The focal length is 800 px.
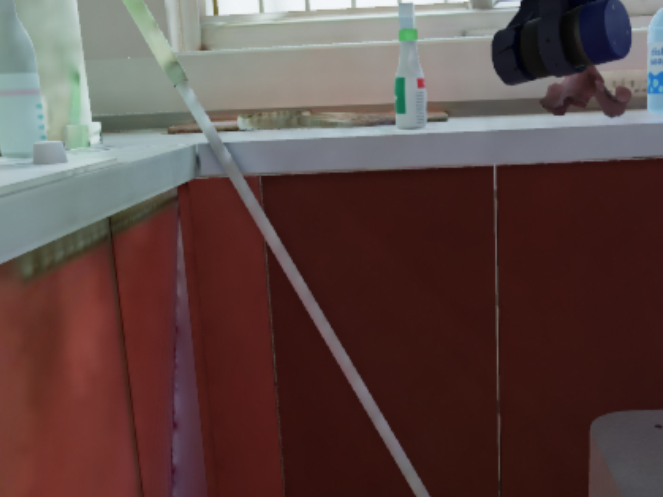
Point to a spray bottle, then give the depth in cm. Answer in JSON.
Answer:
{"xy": [415, 87], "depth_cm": 141.0}

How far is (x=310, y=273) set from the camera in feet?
4.57

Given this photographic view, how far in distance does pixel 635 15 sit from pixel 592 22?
1242mm

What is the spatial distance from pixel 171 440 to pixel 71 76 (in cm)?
59.9

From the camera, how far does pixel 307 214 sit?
54.00 inches

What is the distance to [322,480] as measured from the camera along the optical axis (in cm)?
146.8

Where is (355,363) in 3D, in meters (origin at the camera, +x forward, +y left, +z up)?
(1.417, -0.044, -0.205)

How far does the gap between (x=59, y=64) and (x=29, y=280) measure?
0.60 m

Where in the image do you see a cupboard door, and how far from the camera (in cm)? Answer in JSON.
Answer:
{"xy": [647, 307], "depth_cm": 135.2}

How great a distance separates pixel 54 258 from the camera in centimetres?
85.4

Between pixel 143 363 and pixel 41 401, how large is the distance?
0.30 meters

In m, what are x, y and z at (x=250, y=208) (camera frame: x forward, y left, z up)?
(1.320, 0.130, 0.066)

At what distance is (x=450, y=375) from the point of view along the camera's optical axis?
4.616 feet

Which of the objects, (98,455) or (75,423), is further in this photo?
(98,455)

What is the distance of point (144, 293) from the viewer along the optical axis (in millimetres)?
1132

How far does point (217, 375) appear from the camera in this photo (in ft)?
4.74

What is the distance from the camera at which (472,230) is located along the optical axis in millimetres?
1352

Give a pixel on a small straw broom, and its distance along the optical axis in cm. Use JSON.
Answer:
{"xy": [271, 122], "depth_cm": 164.9}
